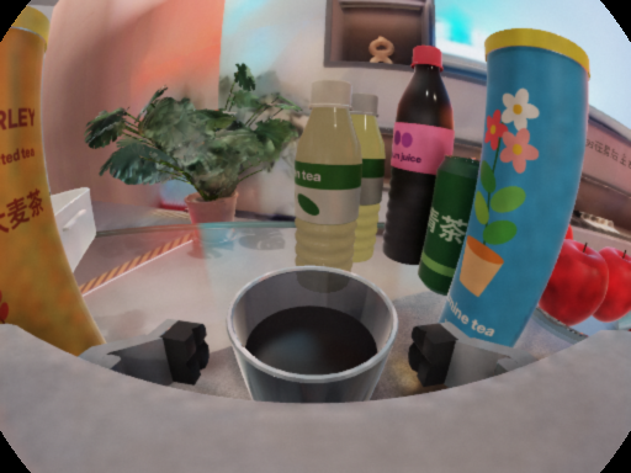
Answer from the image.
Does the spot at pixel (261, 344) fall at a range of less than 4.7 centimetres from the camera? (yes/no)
No.
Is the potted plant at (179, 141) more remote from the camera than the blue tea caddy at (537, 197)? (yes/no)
Yes.
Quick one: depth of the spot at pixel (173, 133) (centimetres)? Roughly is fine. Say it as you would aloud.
Sixty-six centimetres.
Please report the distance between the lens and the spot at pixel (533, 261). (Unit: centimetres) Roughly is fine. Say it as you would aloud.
Ten centimetres.
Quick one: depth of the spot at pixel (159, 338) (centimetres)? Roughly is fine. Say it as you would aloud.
Six centimetres.
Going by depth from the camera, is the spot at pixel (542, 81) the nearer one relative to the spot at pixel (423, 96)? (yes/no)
Yes.
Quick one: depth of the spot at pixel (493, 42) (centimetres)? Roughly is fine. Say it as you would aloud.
Eight centimetres.
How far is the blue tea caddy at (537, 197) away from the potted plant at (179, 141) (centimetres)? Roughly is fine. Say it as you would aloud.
Eighty-two centimetres.
